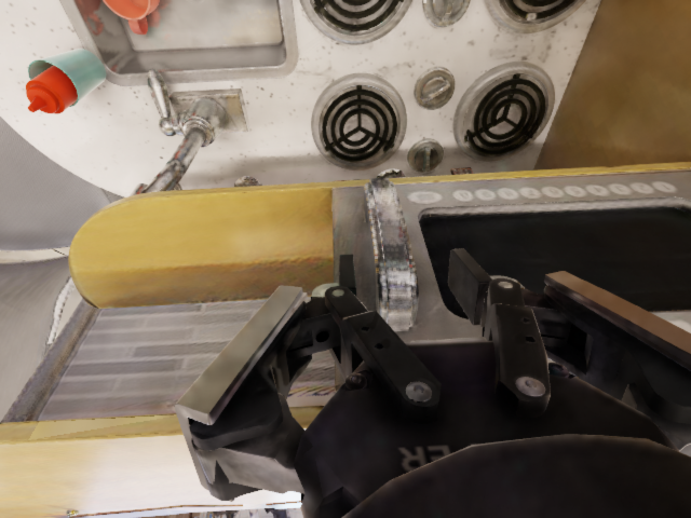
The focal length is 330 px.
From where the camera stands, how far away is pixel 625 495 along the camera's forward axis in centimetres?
3.5

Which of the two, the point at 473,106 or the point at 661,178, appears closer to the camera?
the point at 661,178

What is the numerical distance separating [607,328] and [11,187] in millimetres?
890

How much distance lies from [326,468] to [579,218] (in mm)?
251

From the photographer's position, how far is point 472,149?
49.5cm

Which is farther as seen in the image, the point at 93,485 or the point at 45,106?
the point at 45,106

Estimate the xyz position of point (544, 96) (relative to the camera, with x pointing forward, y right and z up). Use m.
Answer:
(0.447, 0.268, 0.219)

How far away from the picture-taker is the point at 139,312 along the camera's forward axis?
352 millimetres

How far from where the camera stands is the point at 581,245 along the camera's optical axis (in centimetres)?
21.8

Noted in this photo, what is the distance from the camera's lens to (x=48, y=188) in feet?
2.051

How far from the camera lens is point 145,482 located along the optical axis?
7.45 inches

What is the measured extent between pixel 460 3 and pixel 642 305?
36.3 centimetres

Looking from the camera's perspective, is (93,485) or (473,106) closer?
(93,485)

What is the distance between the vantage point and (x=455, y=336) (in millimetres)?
163

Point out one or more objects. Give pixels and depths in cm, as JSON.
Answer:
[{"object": "faucet", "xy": [168, 173], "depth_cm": 32.9}, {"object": "tap lever", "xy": [158, 92], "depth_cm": 40.0}, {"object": "stove knob", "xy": [432, 92], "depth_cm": 43.1}, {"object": "teal cup", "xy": [76, 63], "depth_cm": 37.0}, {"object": "red bottle", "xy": [41, 94], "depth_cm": 34.1}]

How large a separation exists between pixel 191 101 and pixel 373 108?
0.236m

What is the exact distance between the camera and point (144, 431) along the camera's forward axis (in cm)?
13.8

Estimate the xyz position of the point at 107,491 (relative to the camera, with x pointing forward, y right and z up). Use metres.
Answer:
(0.200, -0.143, -0.140)
